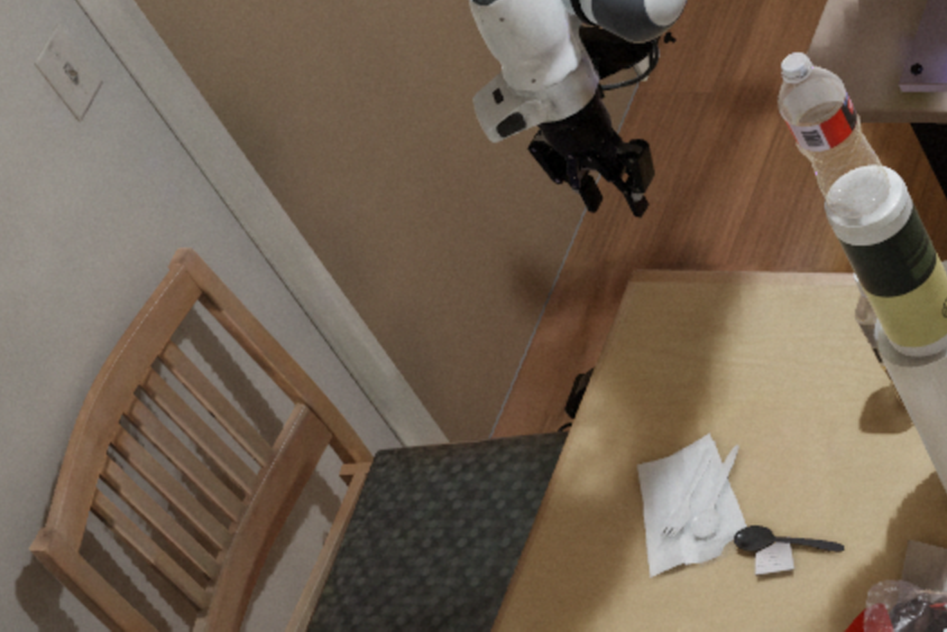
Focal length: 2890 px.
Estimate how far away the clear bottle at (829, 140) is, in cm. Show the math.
Physical size ~ 6.2 cm
Edge pixels: (802, 154), (860, 126)
Size in pixels = sqrt((860 - 802)**2 + (154 - 126)**2) = 64 px
Distance = focal length * physical size / size in pixels = 2890 * 6.2 / 64 = 280.0 cm
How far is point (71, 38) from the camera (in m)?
3.743
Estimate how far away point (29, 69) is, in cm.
368.1
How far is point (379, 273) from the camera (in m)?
4.356
